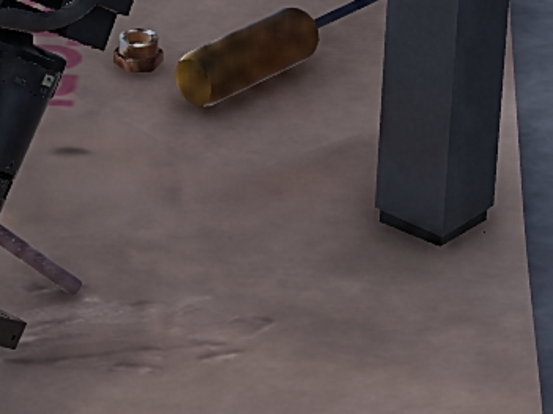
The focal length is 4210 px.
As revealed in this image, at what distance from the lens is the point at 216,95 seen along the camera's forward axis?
229.0cm

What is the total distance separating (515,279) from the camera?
215.0cm

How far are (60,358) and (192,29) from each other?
358 millimetres

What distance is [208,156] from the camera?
7.408 feet

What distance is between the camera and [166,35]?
2375 mm

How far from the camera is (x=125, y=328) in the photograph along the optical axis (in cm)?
210.5

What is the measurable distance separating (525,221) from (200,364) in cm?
23.5

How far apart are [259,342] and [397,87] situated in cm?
16.1

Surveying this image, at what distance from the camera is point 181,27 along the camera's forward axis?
2385 mm

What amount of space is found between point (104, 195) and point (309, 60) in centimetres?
19.2

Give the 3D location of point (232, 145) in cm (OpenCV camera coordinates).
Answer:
(-2.4, -3.3, 226.9)

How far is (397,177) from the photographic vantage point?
218.1 cm

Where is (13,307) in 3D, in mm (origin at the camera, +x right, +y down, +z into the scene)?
(-132, 51, 2118)

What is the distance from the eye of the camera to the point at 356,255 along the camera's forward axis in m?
2.171
